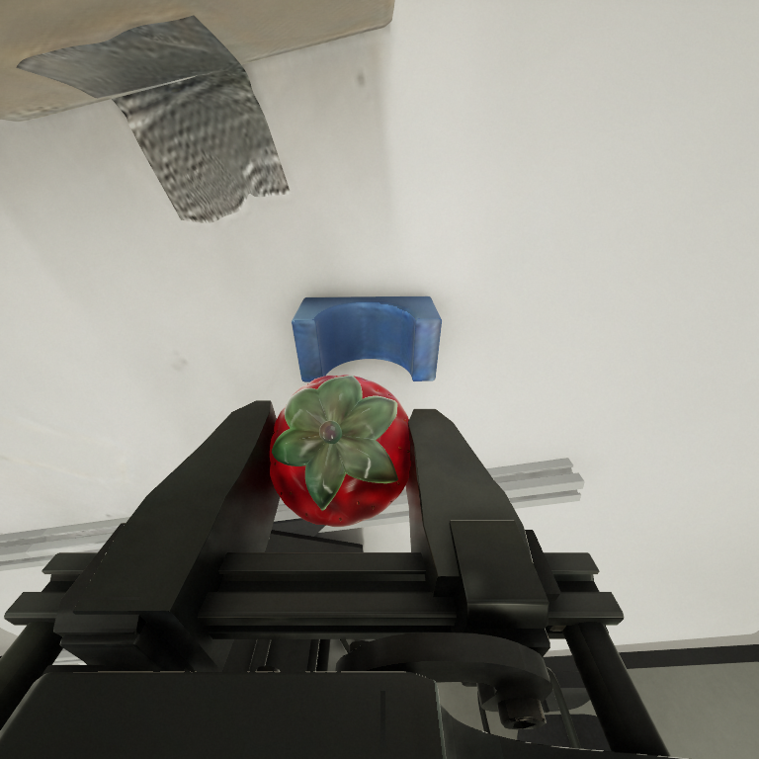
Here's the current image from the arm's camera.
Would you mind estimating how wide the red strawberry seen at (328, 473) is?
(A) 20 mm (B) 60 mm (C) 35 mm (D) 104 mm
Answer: C
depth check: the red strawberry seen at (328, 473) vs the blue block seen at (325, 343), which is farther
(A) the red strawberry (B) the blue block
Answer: B
